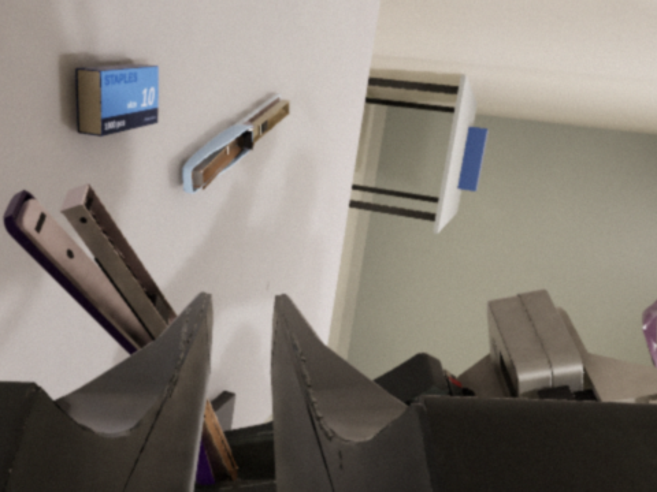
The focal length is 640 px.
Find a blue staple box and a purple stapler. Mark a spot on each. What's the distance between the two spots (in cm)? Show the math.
Blue staple box: at (101, 110), depth ~ 28.3 cm
Purple stapler: at (143, 312), depth ~ 21.0 cm
Offset across the image ~ 8.8 cm
Depth offset = 28.3 - 21.0 = 7.3 cm
Distance = sqrt(offset across the image**2 + depth offset**2) = sqrt(8.8**2 + 7.3**2) = 11.4 cm
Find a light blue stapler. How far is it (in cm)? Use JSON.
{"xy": [197, 168], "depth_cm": 38.9}
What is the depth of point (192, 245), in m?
0.430
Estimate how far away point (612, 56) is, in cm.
169.1
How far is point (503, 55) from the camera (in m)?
1.898
